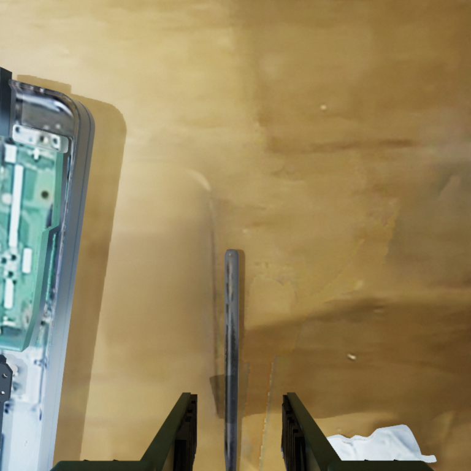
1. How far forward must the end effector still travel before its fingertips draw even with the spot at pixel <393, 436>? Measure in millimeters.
23 mm
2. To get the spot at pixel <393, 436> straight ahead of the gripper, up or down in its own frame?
down
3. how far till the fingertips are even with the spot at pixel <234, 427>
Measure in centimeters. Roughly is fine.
2 cm
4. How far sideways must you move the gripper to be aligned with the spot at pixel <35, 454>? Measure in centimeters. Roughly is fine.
left by 10 cm
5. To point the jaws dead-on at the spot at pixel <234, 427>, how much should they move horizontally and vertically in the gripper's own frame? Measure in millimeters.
left by 2 mm, then down by 12 mm
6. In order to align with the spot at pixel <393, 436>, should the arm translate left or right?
right
